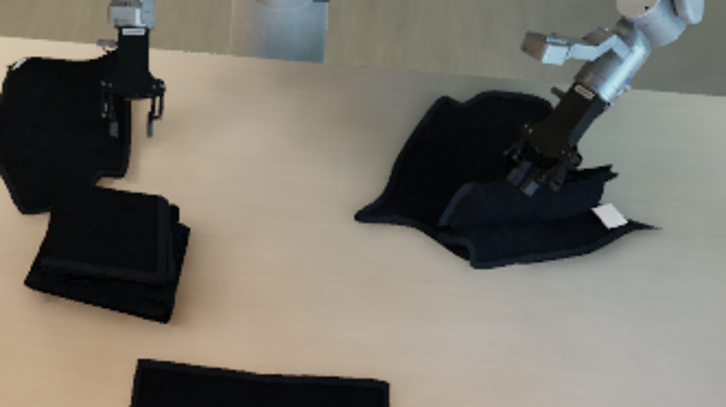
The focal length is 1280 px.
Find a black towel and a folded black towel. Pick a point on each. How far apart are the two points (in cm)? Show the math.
Black towel: at (477, 217), depth ≈ 168.1 cm
Folded black towel: at (101, 233), depth ≈ 160.5 cm
Difference across the image ≈ 48.5 cm
Depth difference = 168.1 - 160.5 = 7.6 cm
Total distance = sqrt(difference across the image^2 + depth difference^2) = sqrt(48.5^2 + 7.6^2) = 49.1 cm
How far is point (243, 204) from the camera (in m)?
1.748
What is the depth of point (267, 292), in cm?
164.8
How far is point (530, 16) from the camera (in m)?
3.273
